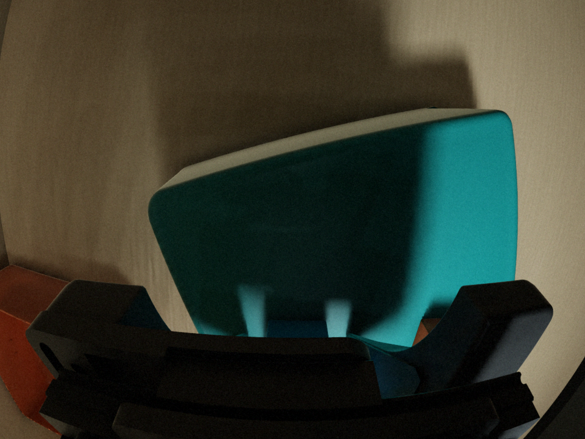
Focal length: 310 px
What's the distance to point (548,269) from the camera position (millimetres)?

About 221 millimetres.

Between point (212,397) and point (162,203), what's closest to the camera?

Point (212,397).

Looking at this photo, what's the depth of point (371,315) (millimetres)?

About 151 millimetres.

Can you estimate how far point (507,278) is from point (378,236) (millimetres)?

About 88 millimetres.

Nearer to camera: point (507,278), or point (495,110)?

Point (495,110).

